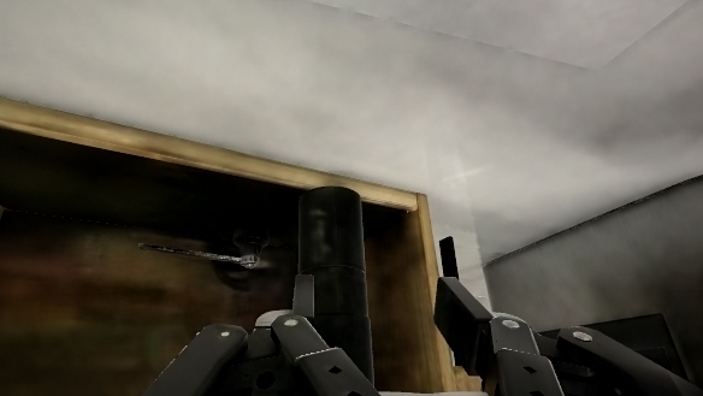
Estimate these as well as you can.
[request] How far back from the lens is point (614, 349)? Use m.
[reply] The depth is 0.111m.
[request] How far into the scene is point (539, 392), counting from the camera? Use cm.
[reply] Close to 8.3cm.
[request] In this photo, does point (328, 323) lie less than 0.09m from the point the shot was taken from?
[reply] no
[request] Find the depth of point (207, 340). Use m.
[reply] Approximately 0.100m.
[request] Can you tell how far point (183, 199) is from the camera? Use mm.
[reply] Somewhere near 221mm.
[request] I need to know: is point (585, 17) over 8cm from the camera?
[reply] yes
